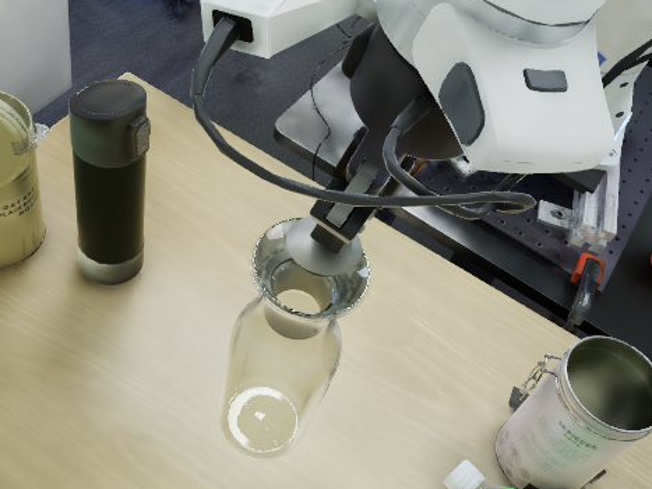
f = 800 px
### Tell me the distance from the camera to the clear glass carafe at x=256, y=397.
618 millimetres.

### Has the black thermos bottle at x=117, y=257 got more than 500 millimetres of space between it and the camera?
Yes.

### Roughly how far is the black thermos bottle at x=117, y=257 from the clear glass carafe at x=256, y=397 in the actual scene?
232 millimetres.

### If you measured straight from the surface at x=138, y=252 to the surface at x=74, y=394 with a ruler, what would you get?
151 millimetres.

### Say which is nearer to the lens: the surface at x=191, y=179 or the surface at x=218, y=475.
The surface at x=218, y=475.

